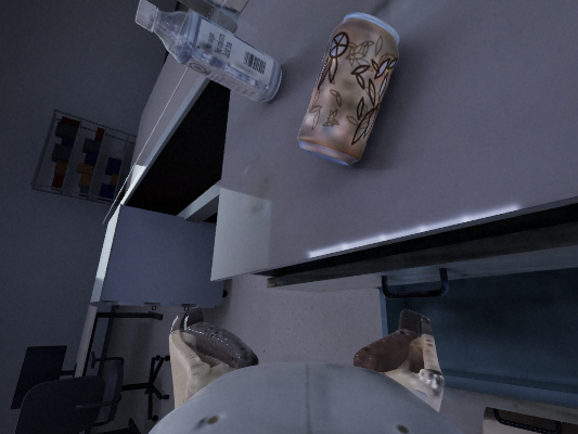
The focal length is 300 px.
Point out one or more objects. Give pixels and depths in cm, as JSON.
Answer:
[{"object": "gold drink can", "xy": [349, 97], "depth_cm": 24.6}, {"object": "clear plastic bottle", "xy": [190, 39], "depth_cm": 39.1}]

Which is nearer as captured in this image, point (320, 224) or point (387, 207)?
point (387, 207)

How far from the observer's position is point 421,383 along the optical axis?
0.355 feet

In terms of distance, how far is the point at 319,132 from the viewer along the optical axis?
25.4 centimetres

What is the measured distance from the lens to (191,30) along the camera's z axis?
391 mm

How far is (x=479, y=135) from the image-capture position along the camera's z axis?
0.657ft

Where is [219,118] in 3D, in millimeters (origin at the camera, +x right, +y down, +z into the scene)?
(-315, -449, 1396)

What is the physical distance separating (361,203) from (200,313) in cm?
17.1

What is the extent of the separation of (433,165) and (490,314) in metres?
0.529

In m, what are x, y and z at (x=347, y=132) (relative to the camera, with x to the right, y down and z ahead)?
(0.050, -0.071, 0.251)

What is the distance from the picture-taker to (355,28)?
0.792ft

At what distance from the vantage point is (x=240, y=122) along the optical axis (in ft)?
1.891

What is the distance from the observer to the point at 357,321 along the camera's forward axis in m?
1.332

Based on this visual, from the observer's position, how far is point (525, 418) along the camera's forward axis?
1.962ft

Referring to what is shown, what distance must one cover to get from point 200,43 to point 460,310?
69.4cm

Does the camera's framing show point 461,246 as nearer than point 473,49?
No

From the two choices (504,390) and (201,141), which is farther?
(201,141)

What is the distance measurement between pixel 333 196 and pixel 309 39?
255 mm
